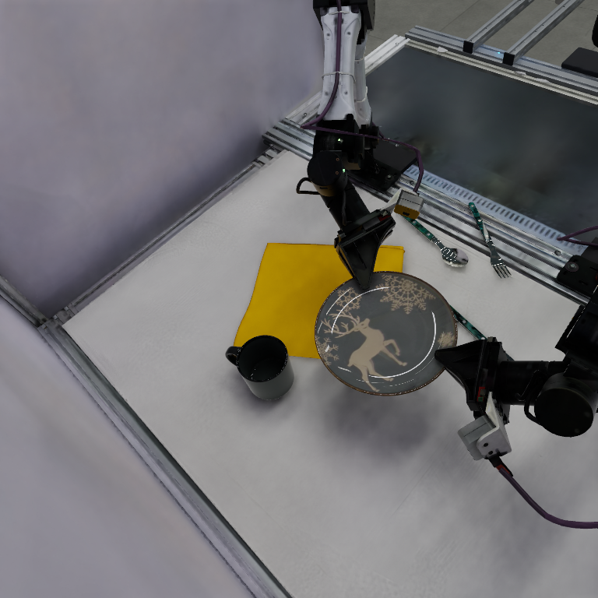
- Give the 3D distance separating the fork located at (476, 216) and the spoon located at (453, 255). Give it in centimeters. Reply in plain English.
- That's roughly 11.1 cm.
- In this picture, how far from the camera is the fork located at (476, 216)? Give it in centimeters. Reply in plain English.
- Looks like 104.2 cm.
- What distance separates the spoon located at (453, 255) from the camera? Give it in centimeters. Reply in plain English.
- Its depth is about 100.5 cm.
